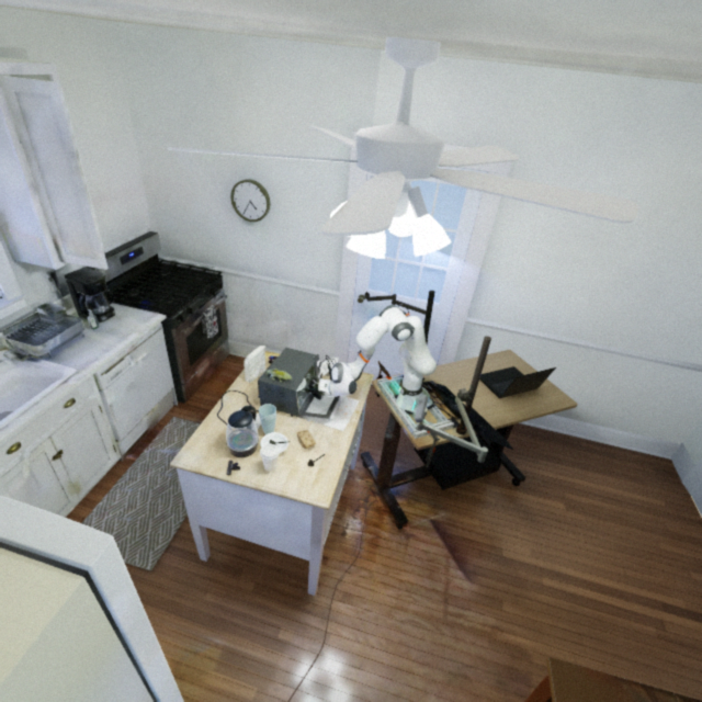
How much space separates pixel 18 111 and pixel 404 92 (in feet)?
6.740

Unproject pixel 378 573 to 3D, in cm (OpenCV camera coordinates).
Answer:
(17.2, 136.6, 256.2)

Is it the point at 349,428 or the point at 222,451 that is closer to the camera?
the point at 222,451

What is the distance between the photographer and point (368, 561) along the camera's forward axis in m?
2.618

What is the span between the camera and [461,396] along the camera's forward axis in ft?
7.020

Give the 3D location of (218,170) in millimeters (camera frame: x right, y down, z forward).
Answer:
(-1028, -1403, 3240)

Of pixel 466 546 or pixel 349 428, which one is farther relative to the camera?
pixel 466 546

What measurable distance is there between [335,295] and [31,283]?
212.1 cm

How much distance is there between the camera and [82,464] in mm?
2652

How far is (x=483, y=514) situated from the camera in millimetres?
2963

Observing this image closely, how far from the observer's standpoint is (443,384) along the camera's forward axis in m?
2.771

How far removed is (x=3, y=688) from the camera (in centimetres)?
64.8

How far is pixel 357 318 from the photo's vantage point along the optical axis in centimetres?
364.3

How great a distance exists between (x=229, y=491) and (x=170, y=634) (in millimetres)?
892

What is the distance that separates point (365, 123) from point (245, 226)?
127.1 centimetres

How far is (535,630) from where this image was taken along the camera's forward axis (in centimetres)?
237.8

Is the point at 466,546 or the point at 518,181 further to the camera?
the point at 466,546

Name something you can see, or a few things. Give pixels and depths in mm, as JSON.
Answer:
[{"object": "coffee maker", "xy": [94, 279], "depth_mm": 2760}, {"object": "glass electric kettle", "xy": [239, 438], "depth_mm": 1996}, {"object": "dish rack", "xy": [23, 339], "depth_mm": 2581}, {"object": "laptop", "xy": [510, 376], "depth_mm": 2869}, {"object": "wall cupboard door", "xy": [55, 182], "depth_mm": 2223}]
